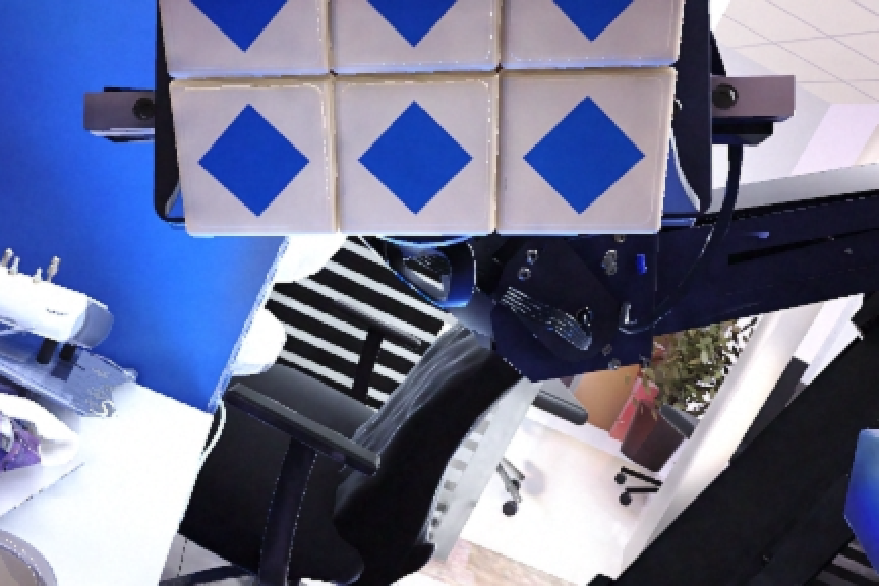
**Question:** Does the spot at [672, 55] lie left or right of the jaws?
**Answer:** Right!

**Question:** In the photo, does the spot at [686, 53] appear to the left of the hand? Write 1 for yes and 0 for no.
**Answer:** 0

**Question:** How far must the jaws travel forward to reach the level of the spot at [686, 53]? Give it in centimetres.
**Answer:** Roughly 12 cm.

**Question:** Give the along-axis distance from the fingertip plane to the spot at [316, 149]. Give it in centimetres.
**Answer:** Roughly 3 cm ahead of the tips.

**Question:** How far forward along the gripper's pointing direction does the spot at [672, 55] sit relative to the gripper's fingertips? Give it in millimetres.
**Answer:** 29 mm.

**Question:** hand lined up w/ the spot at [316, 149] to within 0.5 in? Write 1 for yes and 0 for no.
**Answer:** 0

